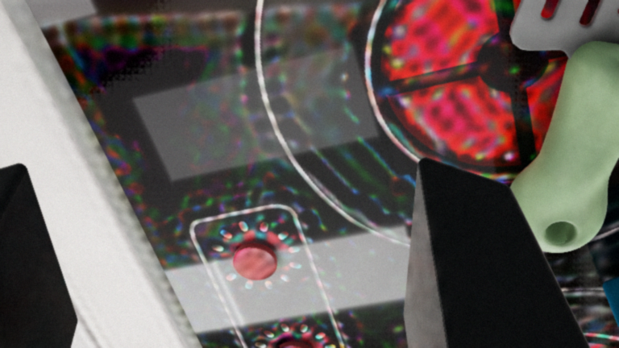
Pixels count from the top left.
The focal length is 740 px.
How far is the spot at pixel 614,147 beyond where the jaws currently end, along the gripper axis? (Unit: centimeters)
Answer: 5.6 cm
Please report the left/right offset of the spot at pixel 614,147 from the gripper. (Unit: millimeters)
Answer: 70 mm right
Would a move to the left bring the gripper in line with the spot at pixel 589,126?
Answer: No
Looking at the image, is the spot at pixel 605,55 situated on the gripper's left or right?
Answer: Right
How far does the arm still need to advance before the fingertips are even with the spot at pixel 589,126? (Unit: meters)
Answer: 0.057 m
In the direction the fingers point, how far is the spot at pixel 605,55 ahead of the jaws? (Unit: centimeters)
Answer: 6.0 cm
